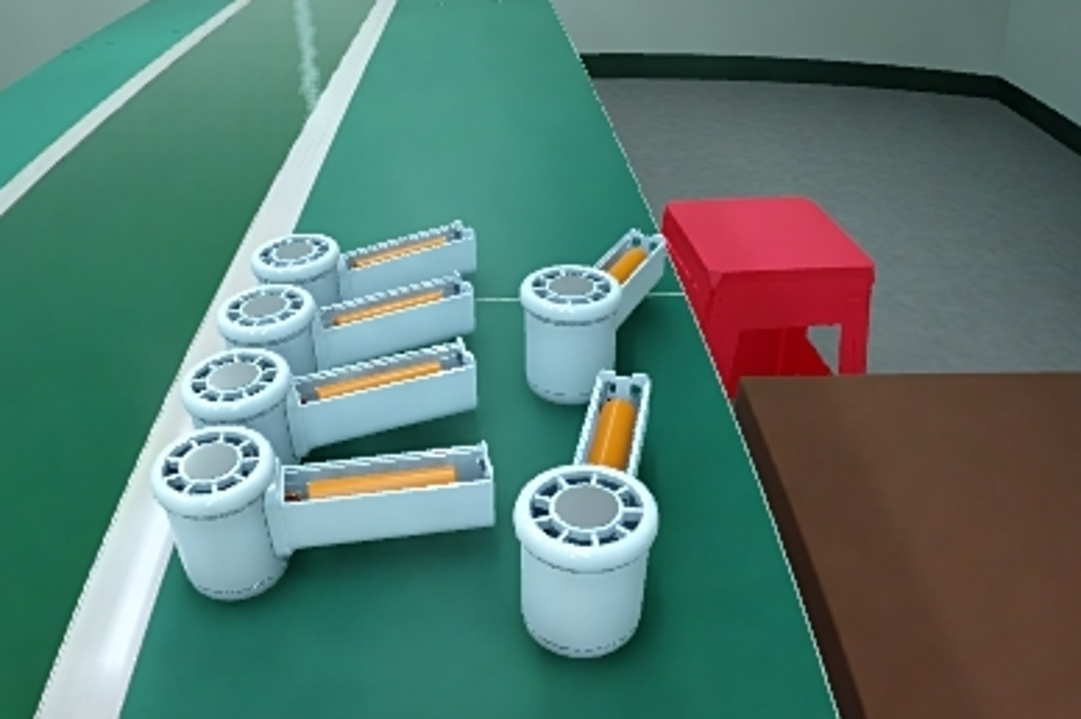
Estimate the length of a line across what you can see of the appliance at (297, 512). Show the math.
True size ~ 14.3 cm
Opposite edges: (164, 512), (492, 512)
Apparent size = 492 - 164 = 328 px
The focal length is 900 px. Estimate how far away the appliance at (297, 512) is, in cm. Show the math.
Depth = focal length * true size / apparent size = 900 * 14.3 / 328 = 39.2 cm
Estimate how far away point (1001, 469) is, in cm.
89.0
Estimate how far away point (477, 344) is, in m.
0.563
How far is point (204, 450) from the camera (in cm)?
38.4
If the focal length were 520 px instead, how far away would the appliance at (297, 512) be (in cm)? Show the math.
Depth = focal length * true size / apparent size = 520 * 14.3 / 328 = 22.7 cm
